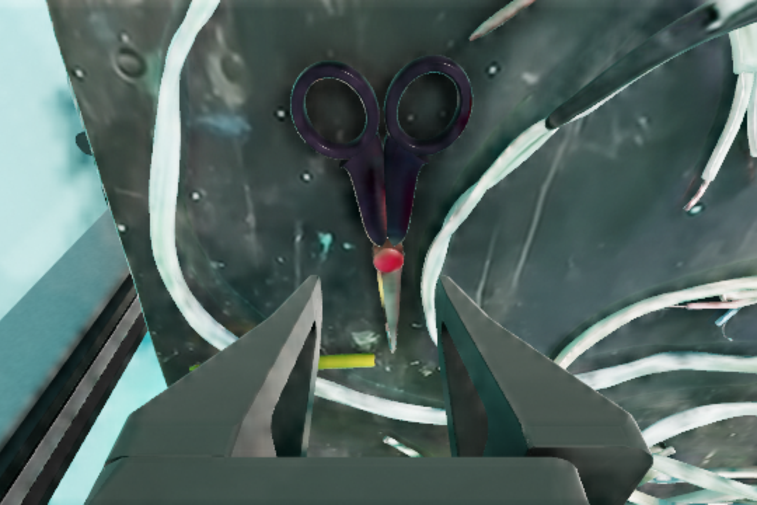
> distance left right from fingers to the yellow rod in centimetres? Tell me briefly.
I'd say 1.1 centimeters left.
> Measured only along the gripper's pointing direction, how far away from the fingertips is the yellow rod in centimetres? Tell me briefly.
Around 3.8 centimeters to go.
> Compute the depth of the black handled scissors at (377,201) in camera coordinates. Measure in centimetres. Tell me briefly.
Estimated at 16.4 centimeters.
> Along the gripper's forward direction, how far do the fingertips have left to the surface at (251,0) in centimetres? Tell me briefly.
That'd be 4.4 centimeters.
> how far ahead along the gripper direction is the surface at (607,72)
Measure in centimetres. Tell me briefly.
Approximately 2.6 centimeters.
> My fingers vs the surface at (607,72): how far apart, left to right in centimetres? Tell me briefly.
Close to 6.6 centimeters right.
> In this wrist-cam shot, is the surface at (251,0) right of the fingers? Answer yes or no.
no
